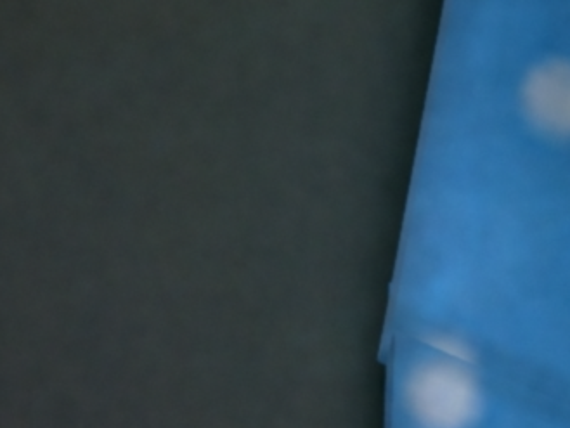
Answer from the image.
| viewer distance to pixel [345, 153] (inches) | 4.9 |
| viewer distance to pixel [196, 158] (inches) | 5.1 |
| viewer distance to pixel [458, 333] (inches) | 4.6 |
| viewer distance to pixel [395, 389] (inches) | 4.7 |
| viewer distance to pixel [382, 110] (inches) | 4.9 |
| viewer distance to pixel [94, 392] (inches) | 5.3 |
